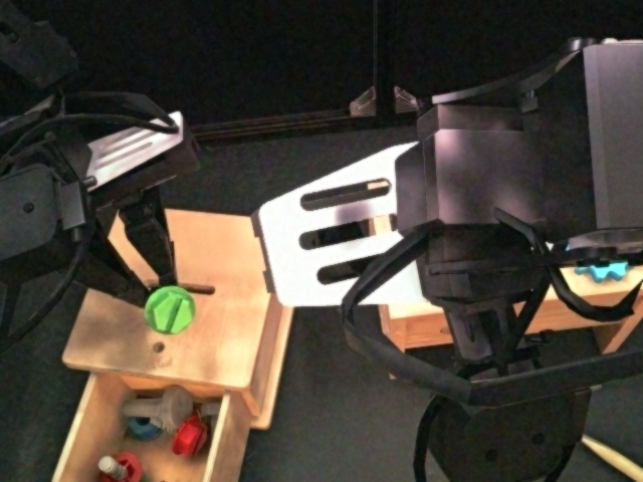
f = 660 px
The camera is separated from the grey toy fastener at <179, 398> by 21.2 inches.
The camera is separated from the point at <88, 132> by 29.8 inches.
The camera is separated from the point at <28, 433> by 23.2 inches.
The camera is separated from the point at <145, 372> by 19.5 inches.
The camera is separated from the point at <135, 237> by 16.2 inches.
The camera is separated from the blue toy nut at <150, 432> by 22.0 inches.
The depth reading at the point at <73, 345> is 20.1 inches.
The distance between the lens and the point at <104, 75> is 26.8 inches.
